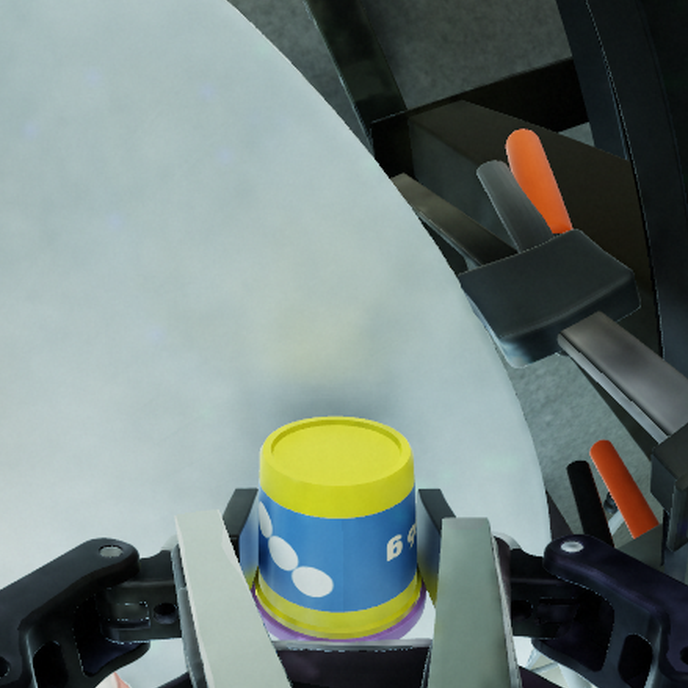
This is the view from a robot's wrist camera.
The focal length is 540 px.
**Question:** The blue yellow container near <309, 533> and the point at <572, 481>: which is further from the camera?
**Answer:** point at <572, 481>

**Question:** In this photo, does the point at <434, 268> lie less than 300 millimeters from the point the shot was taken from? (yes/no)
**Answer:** Yes.

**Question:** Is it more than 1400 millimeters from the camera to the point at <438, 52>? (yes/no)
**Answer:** No.

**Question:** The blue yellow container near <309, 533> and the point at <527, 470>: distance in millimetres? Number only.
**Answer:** 110

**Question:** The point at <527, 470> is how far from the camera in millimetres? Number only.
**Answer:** 197

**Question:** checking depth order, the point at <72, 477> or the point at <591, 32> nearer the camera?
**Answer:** point at <72, 477>

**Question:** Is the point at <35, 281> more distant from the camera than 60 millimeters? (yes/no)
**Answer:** Yes.

